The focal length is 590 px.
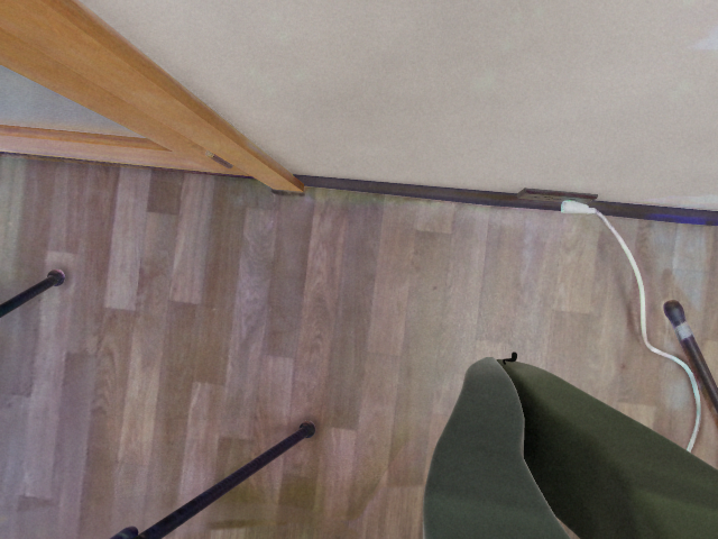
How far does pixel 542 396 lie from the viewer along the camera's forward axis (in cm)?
12.4

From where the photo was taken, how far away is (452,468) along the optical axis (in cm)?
9.6

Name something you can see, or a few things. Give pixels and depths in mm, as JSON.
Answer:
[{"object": "white power plug", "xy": [571, 208], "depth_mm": 951}]

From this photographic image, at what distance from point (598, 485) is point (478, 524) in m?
0.03

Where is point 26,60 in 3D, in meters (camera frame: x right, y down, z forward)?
(-0.305, -0.192, 0.543)

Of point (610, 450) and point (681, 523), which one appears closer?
point (681, 523)

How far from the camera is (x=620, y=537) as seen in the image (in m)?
0.09

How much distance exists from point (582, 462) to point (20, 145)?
1.22m

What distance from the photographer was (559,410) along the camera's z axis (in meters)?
0.12

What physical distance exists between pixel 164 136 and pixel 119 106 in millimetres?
156

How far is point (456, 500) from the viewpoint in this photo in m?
0.09

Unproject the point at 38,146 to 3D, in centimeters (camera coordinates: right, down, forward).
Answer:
(-58.5, -22.4, 108.3)

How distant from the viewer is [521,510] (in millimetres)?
84

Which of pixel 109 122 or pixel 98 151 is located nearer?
pixel 109 122

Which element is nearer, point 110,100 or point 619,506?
point 619,506

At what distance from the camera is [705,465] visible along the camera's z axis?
0.313 feet

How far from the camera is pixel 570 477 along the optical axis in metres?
0.11

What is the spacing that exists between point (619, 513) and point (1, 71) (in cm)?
75.3
